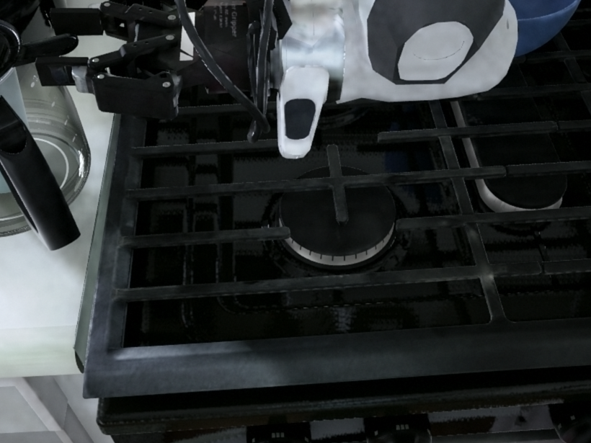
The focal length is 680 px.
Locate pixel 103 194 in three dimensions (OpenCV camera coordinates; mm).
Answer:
(-180, -25, 629)

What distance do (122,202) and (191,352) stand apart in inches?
6.24

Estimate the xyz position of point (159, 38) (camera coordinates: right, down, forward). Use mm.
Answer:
(-101, -136, 499)

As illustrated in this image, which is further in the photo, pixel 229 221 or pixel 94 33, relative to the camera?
pixel 229 221

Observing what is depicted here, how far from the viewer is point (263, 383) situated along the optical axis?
47.2cm

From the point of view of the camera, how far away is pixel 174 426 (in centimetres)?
50.0

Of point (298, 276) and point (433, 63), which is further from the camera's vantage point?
point (298, 276)

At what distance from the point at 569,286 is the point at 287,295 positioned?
0.238 m

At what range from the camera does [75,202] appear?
24.18 inches

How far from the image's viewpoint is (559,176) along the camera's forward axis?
2.045ft

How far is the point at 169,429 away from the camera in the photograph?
1.652 ft

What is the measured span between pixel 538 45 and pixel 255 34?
0.306 m

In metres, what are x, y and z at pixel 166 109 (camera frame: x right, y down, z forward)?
(-0.093, -0.080, 0.480)

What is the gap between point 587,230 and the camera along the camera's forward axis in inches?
24.15

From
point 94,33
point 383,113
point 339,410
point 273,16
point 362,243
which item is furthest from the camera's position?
point 383,113

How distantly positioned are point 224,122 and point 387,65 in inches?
10.92

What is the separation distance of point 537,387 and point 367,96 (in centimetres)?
25.3

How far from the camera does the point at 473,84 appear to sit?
52.0 centimetres

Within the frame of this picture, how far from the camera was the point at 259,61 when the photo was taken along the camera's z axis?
1.196ft

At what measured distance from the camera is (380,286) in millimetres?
586

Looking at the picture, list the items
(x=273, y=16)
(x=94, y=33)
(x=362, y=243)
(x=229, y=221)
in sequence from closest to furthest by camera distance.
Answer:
(x=273, y=16)
(x=94, y=33)
(x=362, y=243)
(x=229, y=221)

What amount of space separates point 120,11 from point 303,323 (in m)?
0.287

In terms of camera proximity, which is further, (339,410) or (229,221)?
(229,221)
